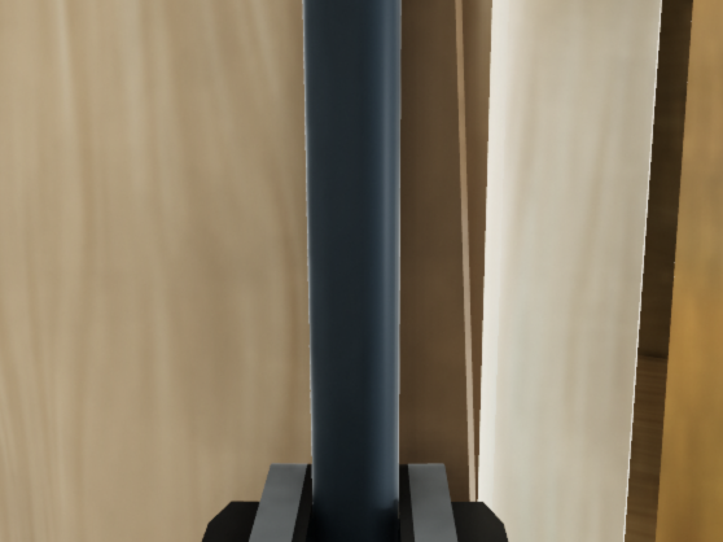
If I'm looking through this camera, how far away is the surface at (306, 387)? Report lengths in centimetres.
Looks like 14.6 cm.
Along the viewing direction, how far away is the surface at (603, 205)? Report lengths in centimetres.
The surface at (603, 205) sits about 12.9 cm away.
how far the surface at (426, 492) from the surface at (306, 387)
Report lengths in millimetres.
41 mm
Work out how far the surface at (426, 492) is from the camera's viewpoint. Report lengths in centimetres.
11.1 cm.
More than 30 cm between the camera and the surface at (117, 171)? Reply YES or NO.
NO
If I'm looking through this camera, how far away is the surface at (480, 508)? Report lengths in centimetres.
Maybe 11.4 cm.
